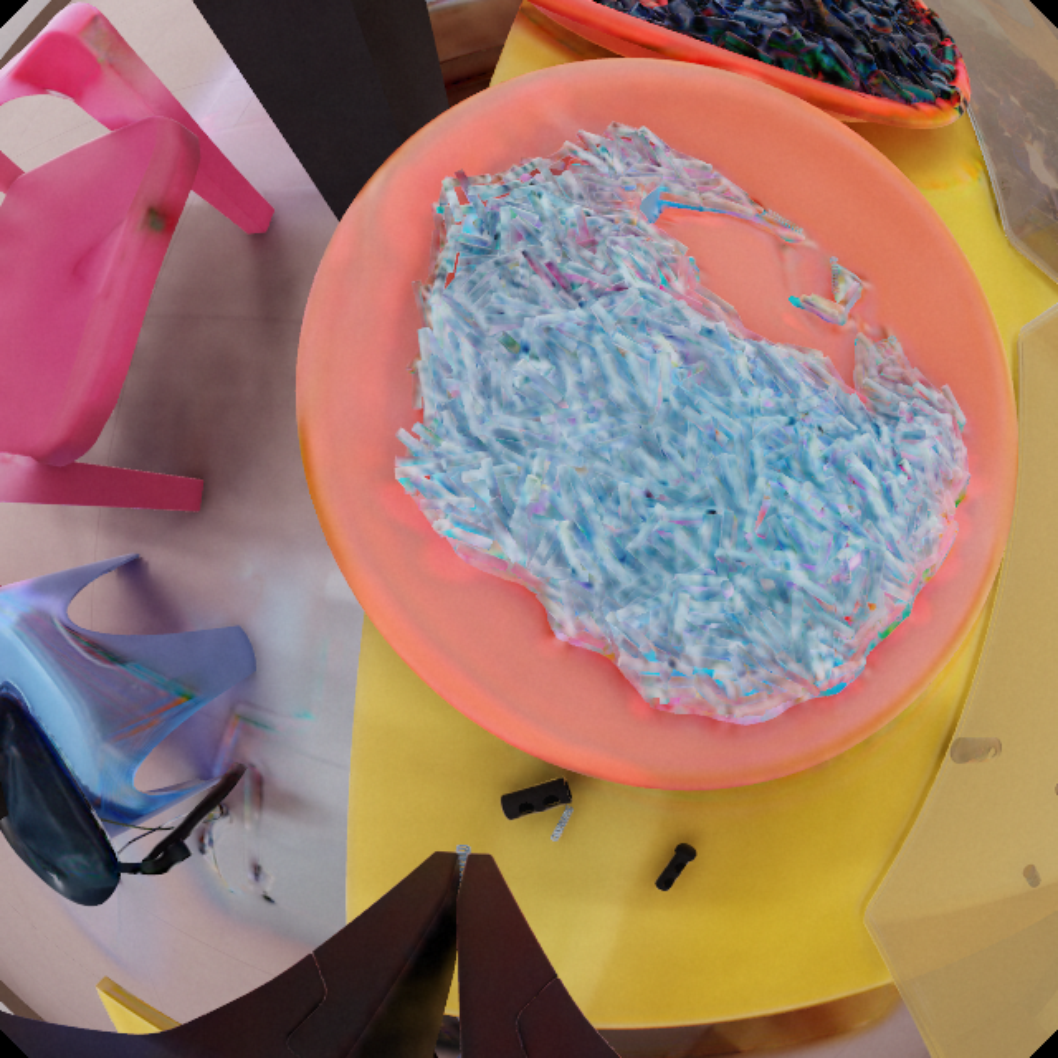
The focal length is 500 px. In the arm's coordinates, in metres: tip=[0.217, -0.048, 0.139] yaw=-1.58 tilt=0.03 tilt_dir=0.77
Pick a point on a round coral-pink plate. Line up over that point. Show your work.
Round coral-pink plate: at (556, 714)
Spot straight below the gripper: (491, 744)
Offset right in the image ~ 0.017 m
Offset up in the image ~ 0.018 m
Image right, in the arm's axes = (cos(yaw), sin(yaw)) = (cos(-1.58), sin(-1.58)) = (-0.009, -1.000)
Image up, in the arm's axes = (-sin(yaw), cos(yaw)) = (1.000, -0.009)
Move = offset right * image right + offset up * image up = 0.017 * (-0.009, -1.000) + 0.018 * (1.000, -0.009) = (0.018, -0.017) m
Goal = tip + move = (0.217, -0.048) + (0.018, -0.017) = (0.235, -0.065) m
Distance to move = sqrt(0.018**2 + (-0.017)**2) = 0.025 m
Already lined up (within 0.02 m)? 0.025 >= 0.02, so no
